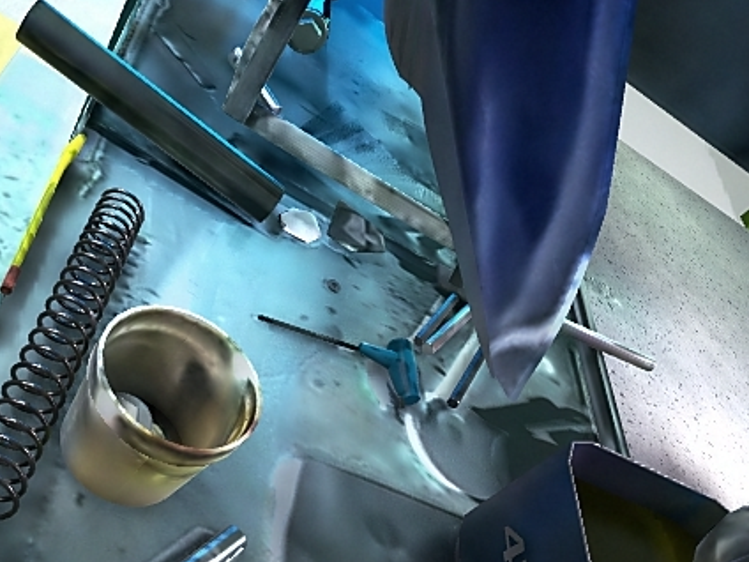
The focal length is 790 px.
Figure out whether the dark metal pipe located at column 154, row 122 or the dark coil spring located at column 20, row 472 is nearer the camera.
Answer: The dark coil spring.
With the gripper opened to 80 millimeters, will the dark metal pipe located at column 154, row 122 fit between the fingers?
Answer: Yes.
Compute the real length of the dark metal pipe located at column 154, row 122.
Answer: About 228 millimeters.
